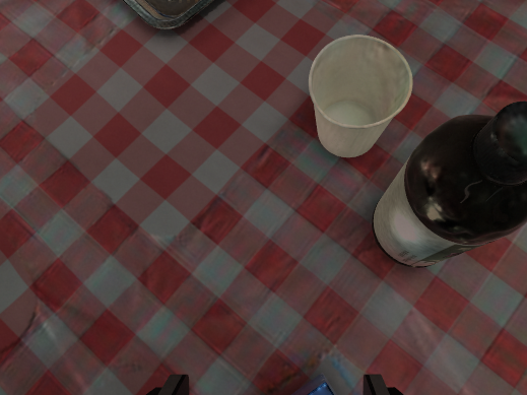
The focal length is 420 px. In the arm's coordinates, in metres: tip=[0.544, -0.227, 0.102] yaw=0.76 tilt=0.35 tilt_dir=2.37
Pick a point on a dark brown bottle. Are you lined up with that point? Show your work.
Dark brown bottle: pixel (442, 176)
Spot straight below the gripper: (287, 358)
Offset right in the image: about 0.076 m
Offset up in the image: about 0.095 m
Image right, in the arm's axes = (cos(yaw), sin(yaw)) = (cos(0.76), sin(0.76)) = (0.725, 0.689)
Image up, in the arm's axes = (-sin(yaw), cos(yaw)) = (-0.689, 0.725)
Move = offset right * image right + offset up * image up = 0.076 * (0.725, 0.689) + 0.095 * (-0.689, 0.725) = (-0.010, 0.121) m
New position = tip + move = (0.544, -0.227) + (-0.010, 0.121) = (0.534, -0.106) m
Distance to move = sqrt((-0.010)^2 + 0.121^2) = 0.121 m
Lined up (within 0.02 m)? 0.121 >= 0.02, so no
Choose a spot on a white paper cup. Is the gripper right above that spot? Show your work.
White paper cup: pixel (352, 107)
Spot straight below the gripper: (287, 358)
Offset right in the image: about 0.057 m
Offset up in the image: about 0.211 m
Image right, in the arm's axes = (cos(yaw), sin(yaw)) = (cos(0.76), sin(0.76)) = (0.725, 0.689)
Image up, in the arm's axes = (-sin(yaw), cos(yaw)) = (-0.689, 0.725)
Move = offset right * image right + offset up * image up = 0.057 * (0.725, 0.689) + 0.211 * (-0.689, 0.725) = (-0.104, 0.192) m
New position = tip + move = (0.544, -0.227) + (-0.104, 0.192) = (0.440, -0.035) m
Distance to move = sqrt((-0.104)^2 + 0.192^2) = 0.218 m
Lined up (within 0.02 m)? 0.218 >= 0.02, so no
